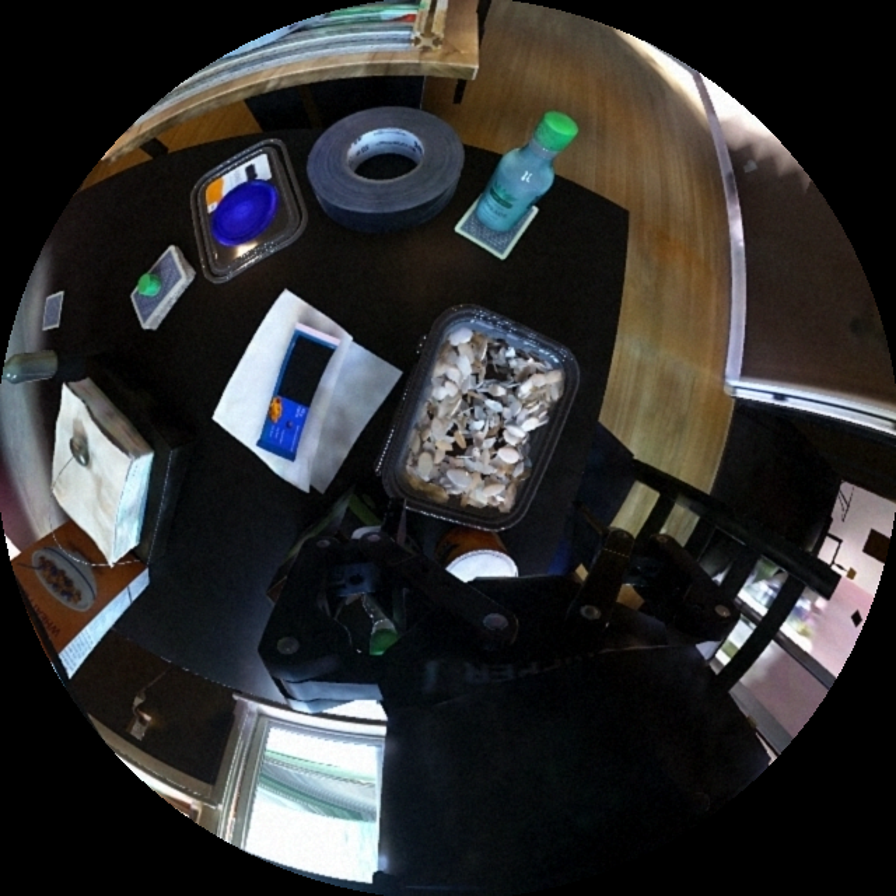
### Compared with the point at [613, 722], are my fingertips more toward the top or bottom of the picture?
Top

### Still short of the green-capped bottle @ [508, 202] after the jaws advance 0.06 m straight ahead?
Yes

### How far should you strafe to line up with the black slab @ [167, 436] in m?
Left 0.332 m

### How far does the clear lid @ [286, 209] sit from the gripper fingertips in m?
0.361 m

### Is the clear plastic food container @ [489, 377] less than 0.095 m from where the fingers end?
No

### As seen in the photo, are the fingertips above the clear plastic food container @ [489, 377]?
No

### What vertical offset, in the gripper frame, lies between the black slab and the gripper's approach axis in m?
Up 0.023 m

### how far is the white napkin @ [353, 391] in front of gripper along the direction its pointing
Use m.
0.155 m

